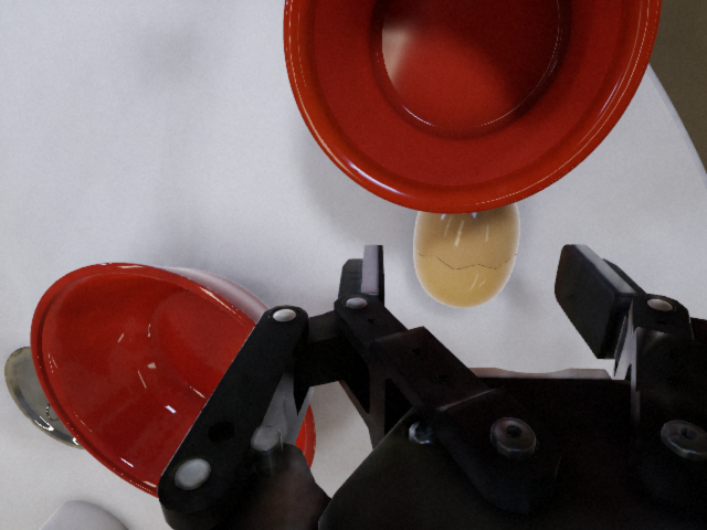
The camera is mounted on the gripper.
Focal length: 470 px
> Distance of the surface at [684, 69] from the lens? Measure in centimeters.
77.8 cm
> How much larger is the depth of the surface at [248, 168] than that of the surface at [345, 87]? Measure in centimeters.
7.9 cm
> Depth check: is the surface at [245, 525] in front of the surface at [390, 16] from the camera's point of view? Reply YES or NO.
YES
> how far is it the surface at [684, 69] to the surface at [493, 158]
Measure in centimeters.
84.9 cm
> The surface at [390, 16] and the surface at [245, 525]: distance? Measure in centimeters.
18.4 cm
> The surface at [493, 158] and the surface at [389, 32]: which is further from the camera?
The surface at [389, 32]
